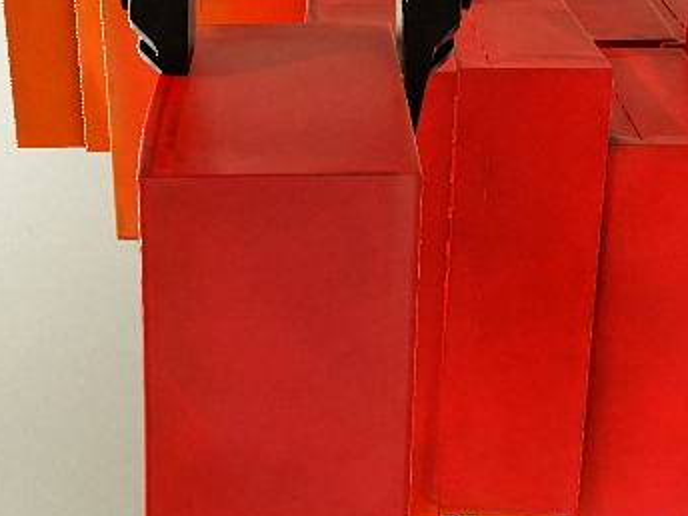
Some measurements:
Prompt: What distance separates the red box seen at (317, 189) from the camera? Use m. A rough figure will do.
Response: ~0.24 m

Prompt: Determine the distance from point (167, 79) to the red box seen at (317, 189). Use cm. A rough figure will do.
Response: ~6 cm

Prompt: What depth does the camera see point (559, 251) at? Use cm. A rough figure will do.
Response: ~45 cm

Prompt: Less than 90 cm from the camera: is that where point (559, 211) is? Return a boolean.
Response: True

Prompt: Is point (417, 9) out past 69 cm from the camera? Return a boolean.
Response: False

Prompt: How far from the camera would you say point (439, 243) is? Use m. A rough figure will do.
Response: ~0.45 m

